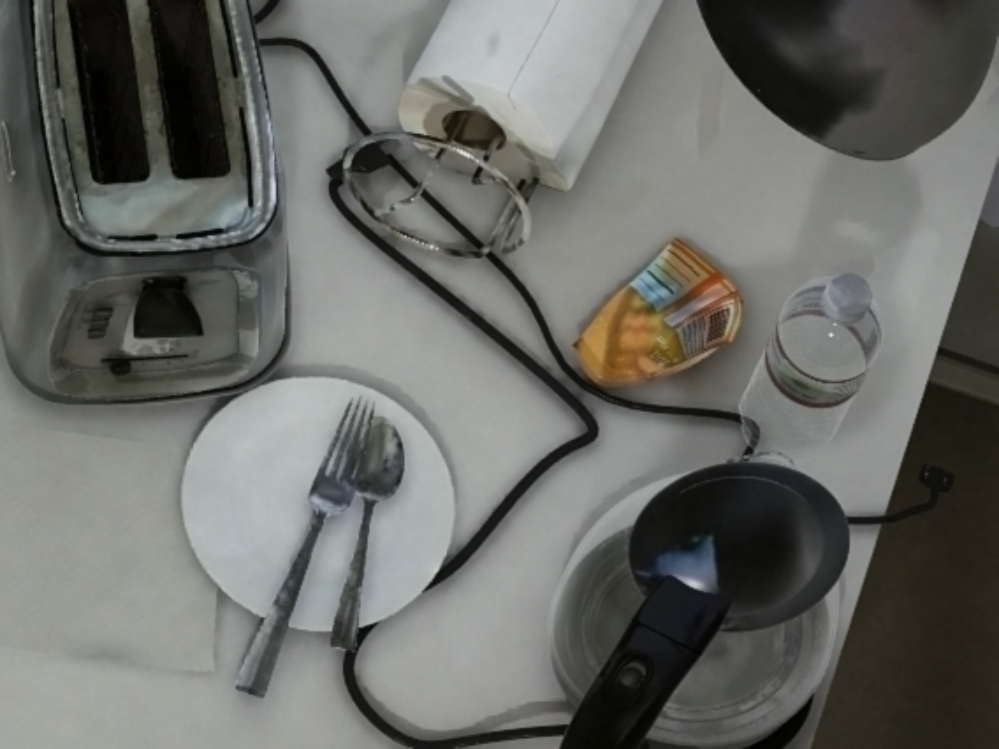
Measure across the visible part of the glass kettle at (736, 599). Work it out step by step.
Actual span ≈ 17.2 cm
Endpoints: (552, 599), (838, 599)
Span in the image = 838 - 552 = 286 px
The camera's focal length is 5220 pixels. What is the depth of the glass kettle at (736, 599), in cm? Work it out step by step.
Depth = focal length × actual span / span in the image = 5220 × 17.2 / 286 = 313.9 cm
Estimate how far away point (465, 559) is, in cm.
323.5
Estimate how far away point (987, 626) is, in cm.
406.7
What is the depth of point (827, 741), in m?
4.012
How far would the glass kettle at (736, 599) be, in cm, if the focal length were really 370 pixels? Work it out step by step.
Depth = focal length × actual span / span in the image = 370 × 17.2 / 286 = 22.3 cm
